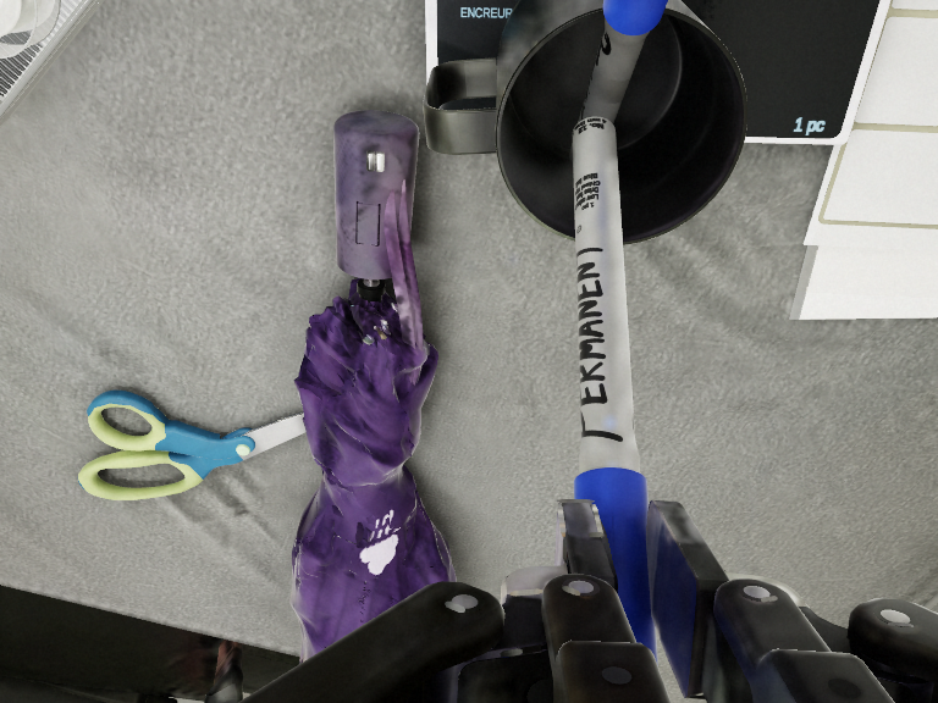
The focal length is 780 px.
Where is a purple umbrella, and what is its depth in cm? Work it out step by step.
Pixel: (359, 574)
Endpoints: (297, 389), (433, 378)
Span in the image = sqrt((433 - 297)^2 + (389 - 378)^2) = 136 px
Real span ≈ 7.5 cm
Depth = focal length * real span / span in the image = 780 * 7.5 / 136 = 43.0 cm
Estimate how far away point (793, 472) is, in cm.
50.6
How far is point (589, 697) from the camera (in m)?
0.09
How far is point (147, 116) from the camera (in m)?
0.38
